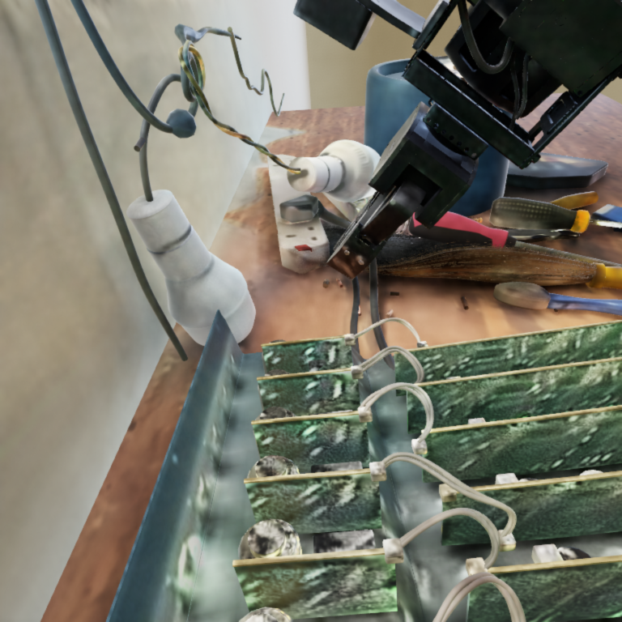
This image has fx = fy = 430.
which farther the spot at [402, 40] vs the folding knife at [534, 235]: the spot at [402, 40]
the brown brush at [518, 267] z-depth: 14 in
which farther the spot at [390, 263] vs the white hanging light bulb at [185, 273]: the spot at [390, 263]
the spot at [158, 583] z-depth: 6 in
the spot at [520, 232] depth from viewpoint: 18 in
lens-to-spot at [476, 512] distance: 6 in
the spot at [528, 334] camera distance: 10 in
